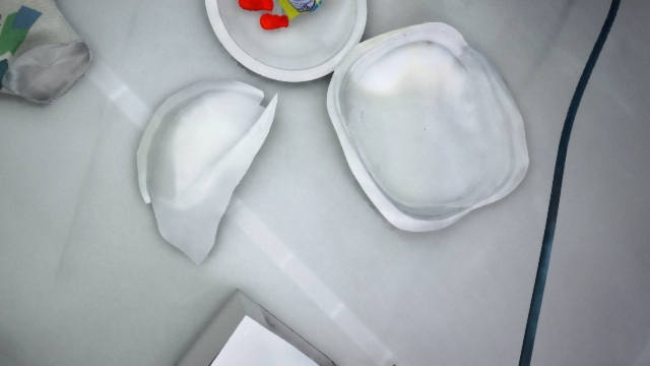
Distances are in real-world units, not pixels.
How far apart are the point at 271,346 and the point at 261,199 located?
0.497 feet

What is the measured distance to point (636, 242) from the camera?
0.538m

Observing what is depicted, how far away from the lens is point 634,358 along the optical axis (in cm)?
53.2

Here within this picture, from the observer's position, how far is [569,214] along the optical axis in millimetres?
517

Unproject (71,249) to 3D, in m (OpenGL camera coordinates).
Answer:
(-0.215, -0.056, -0.394)

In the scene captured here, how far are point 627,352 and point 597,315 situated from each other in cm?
5.9

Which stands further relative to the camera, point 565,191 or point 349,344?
point 565,191

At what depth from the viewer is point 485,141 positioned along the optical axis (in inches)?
19.37

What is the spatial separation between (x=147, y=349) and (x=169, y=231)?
10.5 cm

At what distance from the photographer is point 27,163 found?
0.388 metres

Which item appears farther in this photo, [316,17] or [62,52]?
[316,17]

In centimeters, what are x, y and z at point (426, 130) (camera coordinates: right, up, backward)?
(10.2, 5.3, -46.9)

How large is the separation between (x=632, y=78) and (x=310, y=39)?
386mm

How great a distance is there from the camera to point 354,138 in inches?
17.76

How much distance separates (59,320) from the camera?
39.0 centimetres

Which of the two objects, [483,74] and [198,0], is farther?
[483,74]

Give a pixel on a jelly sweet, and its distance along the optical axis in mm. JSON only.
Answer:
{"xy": [268, 19], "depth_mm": 432}

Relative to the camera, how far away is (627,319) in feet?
1.743
